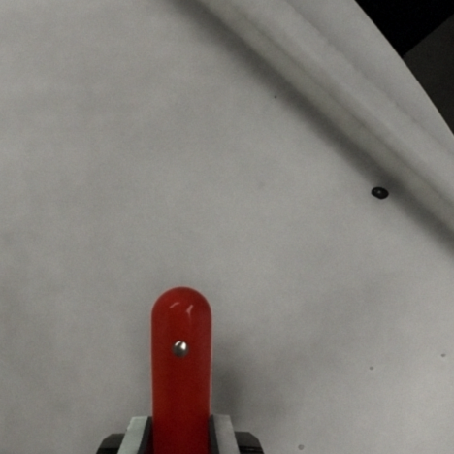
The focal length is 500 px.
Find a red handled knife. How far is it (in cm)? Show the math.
Location: (181, 333)
Edge pixels: (152, 405), (210, 405)
Apparent size = 210 − 152 = 58 px
Physical size ≈ 1.6 cm
Depth = focal length × physical size / apparent size = 500 × 1.6 / 58 = 13.8 cm
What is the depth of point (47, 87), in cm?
19.3
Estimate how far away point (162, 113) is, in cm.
19.5
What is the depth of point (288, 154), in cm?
19.7
